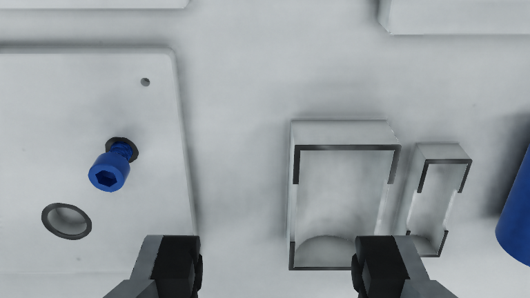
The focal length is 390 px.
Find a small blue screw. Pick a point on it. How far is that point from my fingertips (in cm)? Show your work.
Where the fingertips would meet: at (277, 247), depth ≈ 11.6 cm
Small blue screw: at (99, 174), depth ≈ 14.2 cm
Ahead = object depth - fingertip depth = 14.2 - 11.6 = 2.6 cm
Right of the fingertips ≈ -6.4 cm
Down from the fingertips ≈ -2.0 cm
Straight-line distance = sqrt(ahead^2 + right^2 + down^2) = sqrt(2.6^2 + (-6.4)^2 + (-2.0)^2) = 7.2 cm
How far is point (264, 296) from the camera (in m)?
0.217
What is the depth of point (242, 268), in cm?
20.5
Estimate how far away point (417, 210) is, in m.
0.184
